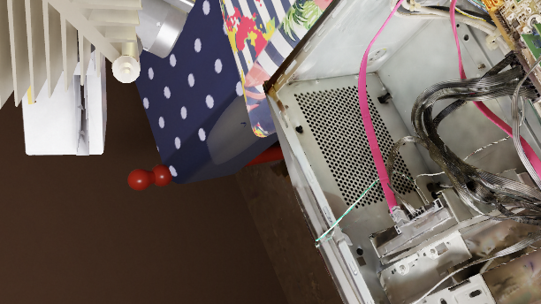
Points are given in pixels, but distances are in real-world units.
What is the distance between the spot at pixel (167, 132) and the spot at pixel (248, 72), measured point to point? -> The spot at pixel (167, 132) and the spot at pixel (248, 72) are 0.541 meters apart.
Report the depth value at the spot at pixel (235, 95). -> From where the picture was taken, the spot at pixel (235, 95) is about 1.447 meters away.
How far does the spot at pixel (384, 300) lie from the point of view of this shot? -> The z-distance from the camera to the spot at pixel (384, 300) is 0.603 meters.
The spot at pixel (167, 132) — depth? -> In camera coordinates, the spot at pixel (167, 132) has a depth of 1.753 meters.
